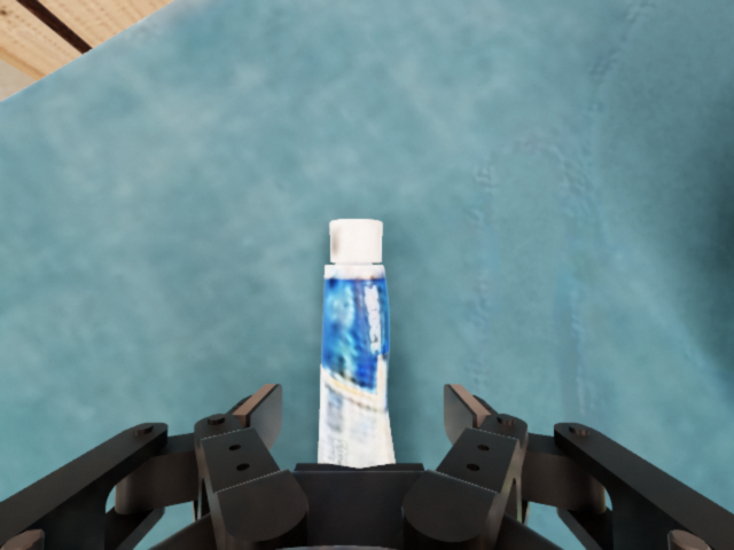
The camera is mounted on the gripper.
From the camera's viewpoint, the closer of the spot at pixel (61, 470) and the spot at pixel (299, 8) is the spot at pixel (61, 470).
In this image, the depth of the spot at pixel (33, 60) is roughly 750 millimeters.
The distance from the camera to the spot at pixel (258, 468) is 60 millimeters.
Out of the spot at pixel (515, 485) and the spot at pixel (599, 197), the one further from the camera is the spot at pixel (599, 197).
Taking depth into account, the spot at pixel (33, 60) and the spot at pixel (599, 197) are 1229 millimeters apart.
